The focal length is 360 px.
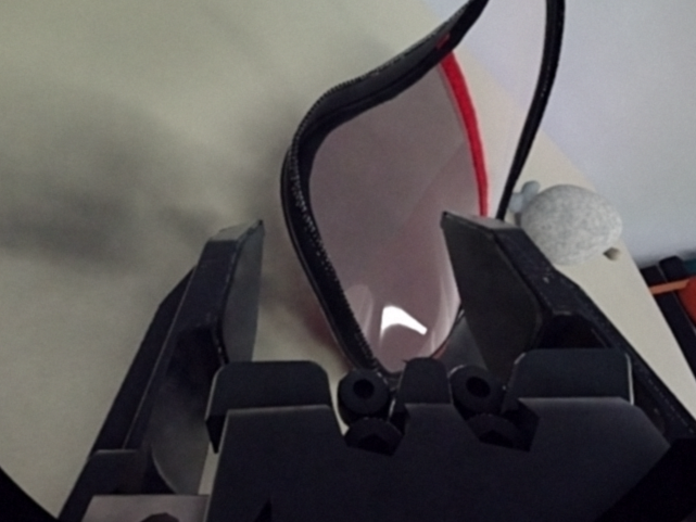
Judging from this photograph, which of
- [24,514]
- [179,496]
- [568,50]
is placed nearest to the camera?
[24,514]

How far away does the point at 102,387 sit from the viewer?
3.67 inches

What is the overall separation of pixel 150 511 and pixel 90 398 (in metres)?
0.075

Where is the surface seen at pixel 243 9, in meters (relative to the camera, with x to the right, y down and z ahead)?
(-0.067, -0.159, 0.203)

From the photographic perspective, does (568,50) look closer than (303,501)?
No

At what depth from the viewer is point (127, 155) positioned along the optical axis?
0.119m

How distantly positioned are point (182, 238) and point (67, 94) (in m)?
0.064

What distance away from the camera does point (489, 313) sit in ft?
0.275

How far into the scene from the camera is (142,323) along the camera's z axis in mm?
105

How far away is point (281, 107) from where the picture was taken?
0.192 m

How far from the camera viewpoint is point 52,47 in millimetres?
113

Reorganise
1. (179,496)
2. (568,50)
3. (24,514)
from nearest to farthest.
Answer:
1. (24,514)
2. (179,496)
3. (568,50)

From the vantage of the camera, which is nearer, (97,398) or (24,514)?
(24,514)

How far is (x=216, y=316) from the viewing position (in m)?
0.061

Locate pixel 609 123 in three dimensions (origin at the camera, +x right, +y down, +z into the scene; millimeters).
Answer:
(585, -324, 840)

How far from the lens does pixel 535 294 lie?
0.067 m

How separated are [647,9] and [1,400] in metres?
0.928

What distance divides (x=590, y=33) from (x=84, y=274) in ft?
2.831

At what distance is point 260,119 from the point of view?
17.5cm

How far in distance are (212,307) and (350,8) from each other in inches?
14.50

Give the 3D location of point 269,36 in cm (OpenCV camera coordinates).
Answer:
(-5.2, -14.6, 21.1)

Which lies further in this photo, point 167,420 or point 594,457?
point 167,420
